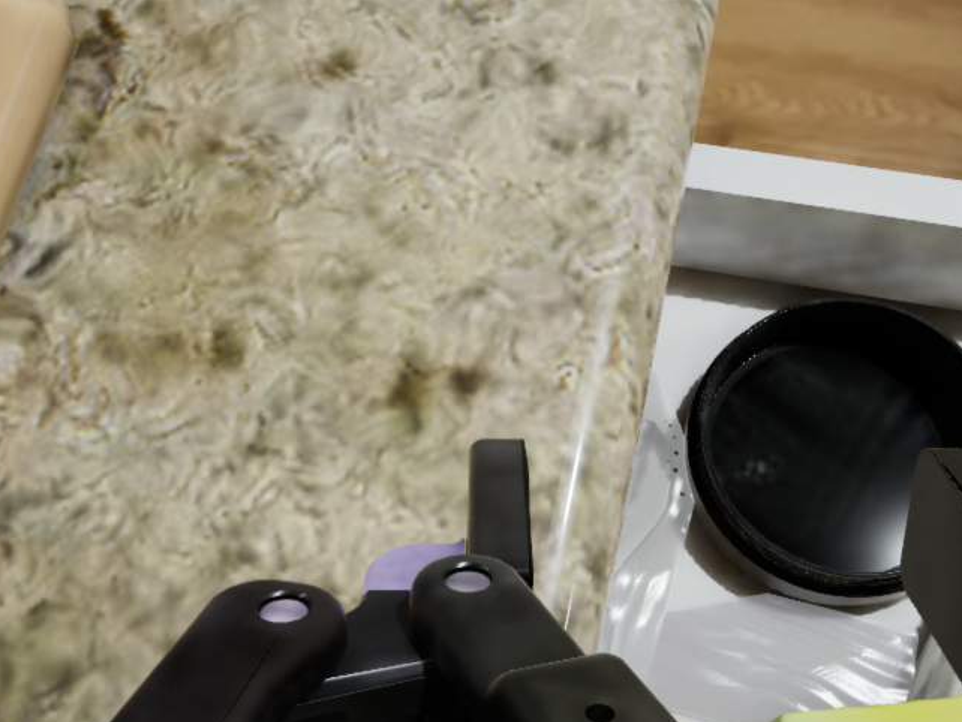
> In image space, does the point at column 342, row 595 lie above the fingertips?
No
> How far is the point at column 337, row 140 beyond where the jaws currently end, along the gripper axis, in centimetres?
14.5 centimetres
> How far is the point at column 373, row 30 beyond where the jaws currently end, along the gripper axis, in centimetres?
16.7 centimetres
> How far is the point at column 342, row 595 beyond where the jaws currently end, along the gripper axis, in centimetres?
6.7 centimetres
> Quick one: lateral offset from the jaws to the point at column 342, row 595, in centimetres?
6.4 centimetres left
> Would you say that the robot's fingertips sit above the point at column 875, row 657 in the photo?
Yes
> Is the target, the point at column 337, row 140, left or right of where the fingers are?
Left
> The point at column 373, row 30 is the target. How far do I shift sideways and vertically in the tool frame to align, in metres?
0.064 metres left, 0.052 metres up
